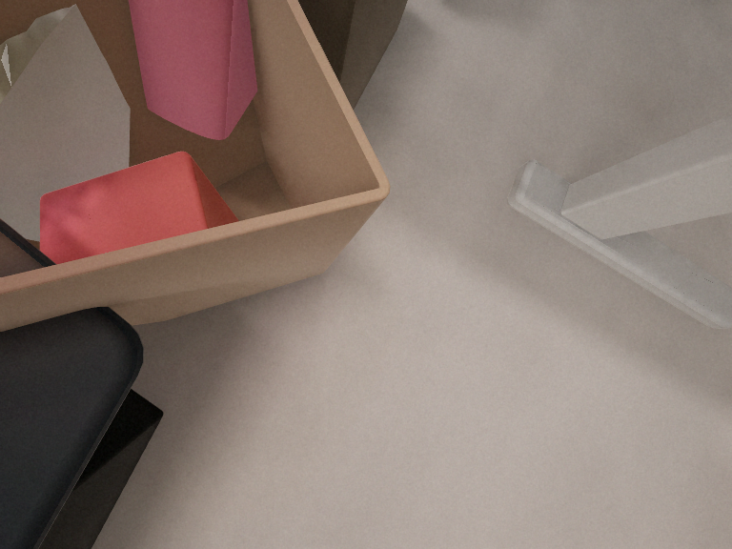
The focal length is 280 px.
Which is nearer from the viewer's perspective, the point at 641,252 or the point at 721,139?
the point at 721,139

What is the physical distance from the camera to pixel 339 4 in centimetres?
16.4

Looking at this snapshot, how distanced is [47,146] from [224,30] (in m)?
0.118

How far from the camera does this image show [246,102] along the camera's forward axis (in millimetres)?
191

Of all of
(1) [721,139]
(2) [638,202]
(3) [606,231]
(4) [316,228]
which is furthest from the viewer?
(3) [606,231]

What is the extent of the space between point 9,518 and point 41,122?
0.573 feet

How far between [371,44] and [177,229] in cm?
24.6

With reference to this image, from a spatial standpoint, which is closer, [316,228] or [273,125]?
[316,228]

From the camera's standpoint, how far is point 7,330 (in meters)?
0.110

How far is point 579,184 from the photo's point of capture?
38.0 centimetres

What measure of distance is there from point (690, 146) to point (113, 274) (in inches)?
17.33

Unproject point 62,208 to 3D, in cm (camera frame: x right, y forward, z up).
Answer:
(-16.9, 15.8, 3.7)

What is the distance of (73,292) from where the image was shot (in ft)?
0.289

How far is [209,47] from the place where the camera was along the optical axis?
0.455 ft

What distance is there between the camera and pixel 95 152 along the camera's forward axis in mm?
179

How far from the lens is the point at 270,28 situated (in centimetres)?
12.0

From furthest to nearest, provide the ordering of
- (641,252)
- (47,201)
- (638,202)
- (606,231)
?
(641,252)
(606,231)
(638,202)
(47,201)

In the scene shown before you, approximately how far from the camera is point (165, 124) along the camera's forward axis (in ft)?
0.661

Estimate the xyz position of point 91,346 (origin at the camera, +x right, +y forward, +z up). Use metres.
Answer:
(-0.112, 0.116, -0.029)

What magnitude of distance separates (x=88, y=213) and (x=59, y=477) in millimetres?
130

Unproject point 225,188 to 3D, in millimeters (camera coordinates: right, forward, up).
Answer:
(-158, 318, 97)

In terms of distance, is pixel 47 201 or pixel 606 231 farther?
pixel 606 231

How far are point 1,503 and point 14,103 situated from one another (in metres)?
0.166
